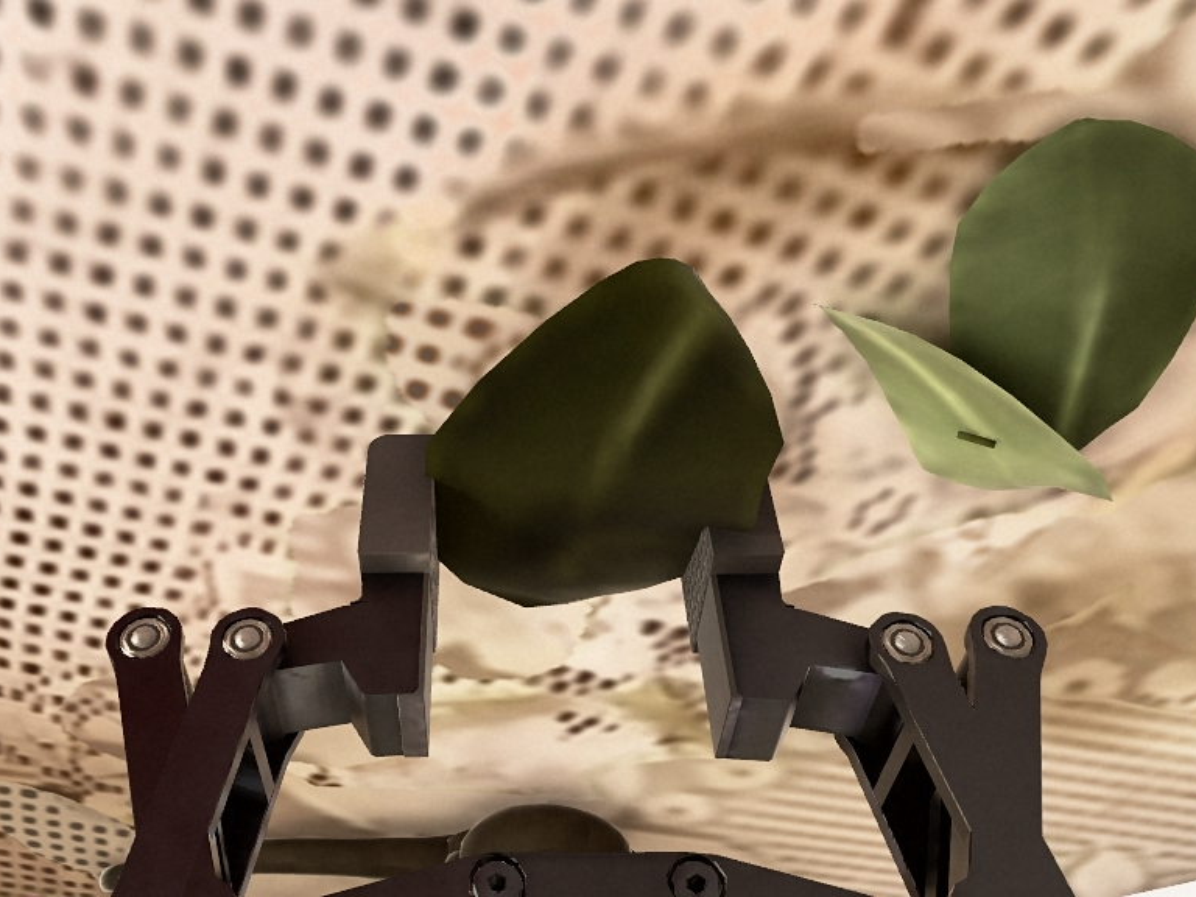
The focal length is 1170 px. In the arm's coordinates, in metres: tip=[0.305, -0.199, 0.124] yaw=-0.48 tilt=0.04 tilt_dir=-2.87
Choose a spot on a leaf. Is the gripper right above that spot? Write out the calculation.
Leaf: pixel (1086, 254)
Going straight down, the gripper lands at: (557, 228)
Gap right in the picture ≈ 0.077 m
Gap up in the picture ≈ 0.002 m
Picture right, in the arm's axes = (cos(yaw), sin(yaw)) = (cos(-0.48), sin(-0.48)) = (0.887, -0.462)
Picture up, in the arm's axes = (-sin(yaw), cos(yaw)) = (0.462, 0.887)
Move = gap right × picture right + gap up × picture up = 0.077 × (0.887, -0.462) + 0.002 × (0.462, 0.887) = (0.069, -0.034) m
Target = tip + move = (0.305, -0.199) + (0.069, -0.034) = (0.374, -0.233) m
Length of the move = √(0.069² + (-0.034)²) = 0.077 m
Lined up (within 0.02 m)? 0.077 ≥ 0.02, so no
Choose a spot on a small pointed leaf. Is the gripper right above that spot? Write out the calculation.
Small pointed leaf: pixel (1003, 441)
Going straight down, the gripper lands at: (557, 228)
Gap right in the picture ≈ 0.074 m
Gap up in the picture ≈ -0.031 m
Picture right, in the arm's axes = (cos(yaw), sin(yaw)) = (cos(-0.48), sin(-0.48)) = (0.887, -0.462)
Picture up, in the arm's axes = (-sin(yaw), cos(yaw)) = (0.462, 0.887)
Move = gap right × picture right + gap up × picture up = 0.074 × (0.887, -0.462) + (-0.031) × (0.462, 0.887) = (0.051, -0.062) m
Target = tip + move = (0.305, -0.199) + (0.051, -0.062) = (0.356, -0.261) m
Length of the move = √(0.051² + (-0.062)²) = 0.080 m
Lined up (within 0.02 m)? 0.080 ≥ 0.02, so no
